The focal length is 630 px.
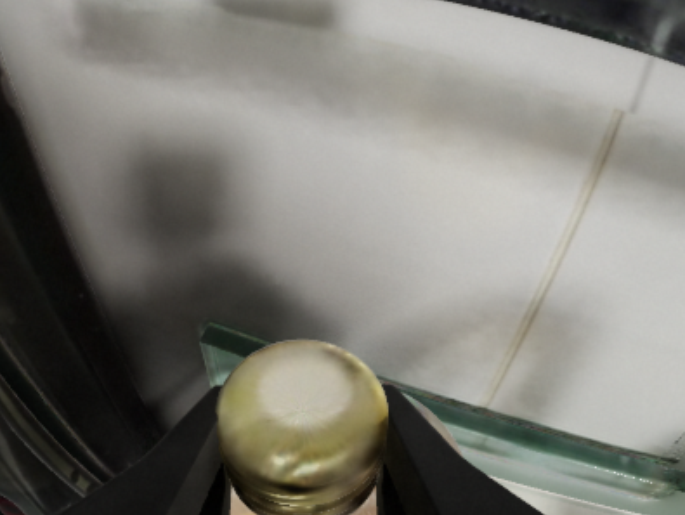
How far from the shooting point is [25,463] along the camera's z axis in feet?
1.11

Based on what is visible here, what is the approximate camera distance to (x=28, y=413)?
1.034 ft

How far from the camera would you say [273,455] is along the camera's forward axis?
91 millimetres

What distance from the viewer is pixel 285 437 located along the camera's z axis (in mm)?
93

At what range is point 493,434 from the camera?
10.75 inches

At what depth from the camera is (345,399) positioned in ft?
0.32

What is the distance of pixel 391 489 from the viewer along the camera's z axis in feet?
0.34
